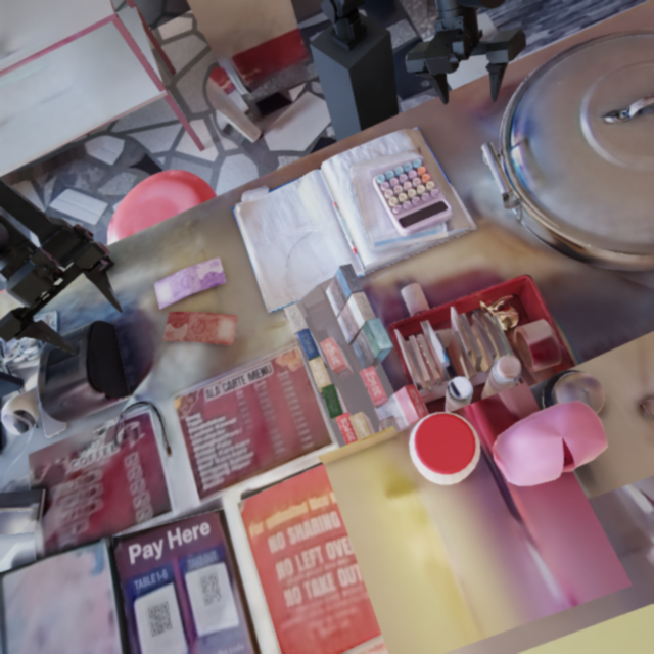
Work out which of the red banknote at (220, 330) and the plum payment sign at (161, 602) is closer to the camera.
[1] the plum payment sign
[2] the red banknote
[1]

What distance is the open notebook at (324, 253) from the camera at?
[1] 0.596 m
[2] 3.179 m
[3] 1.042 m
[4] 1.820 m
[3]

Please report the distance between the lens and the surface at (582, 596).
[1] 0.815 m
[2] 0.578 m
[2]

